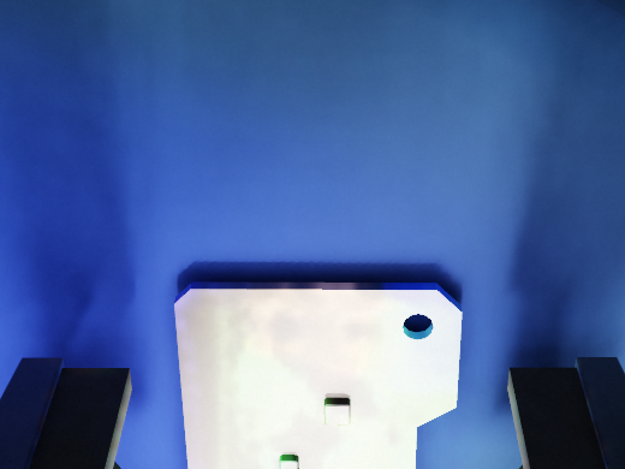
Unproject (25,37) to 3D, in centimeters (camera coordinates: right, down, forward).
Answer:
(-3.0, -2.0, 13.0)

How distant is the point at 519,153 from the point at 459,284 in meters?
0.018

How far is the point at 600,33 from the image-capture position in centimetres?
13.0

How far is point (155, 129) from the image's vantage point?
135mm

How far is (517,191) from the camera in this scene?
0.451 feet

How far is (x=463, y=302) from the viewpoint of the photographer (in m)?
0.145

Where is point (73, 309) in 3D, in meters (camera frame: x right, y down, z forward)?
(-0.028, 0.009, 0.147)

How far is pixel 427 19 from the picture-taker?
0.128 metres

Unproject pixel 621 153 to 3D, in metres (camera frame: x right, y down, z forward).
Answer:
(0.034, -0.009, 0.135)

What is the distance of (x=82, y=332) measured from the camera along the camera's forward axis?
0.149 m

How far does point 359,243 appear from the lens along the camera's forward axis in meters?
0.141

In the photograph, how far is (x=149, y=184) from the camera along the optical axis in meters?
0.138

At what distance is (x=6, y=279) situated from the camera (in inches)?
5.71
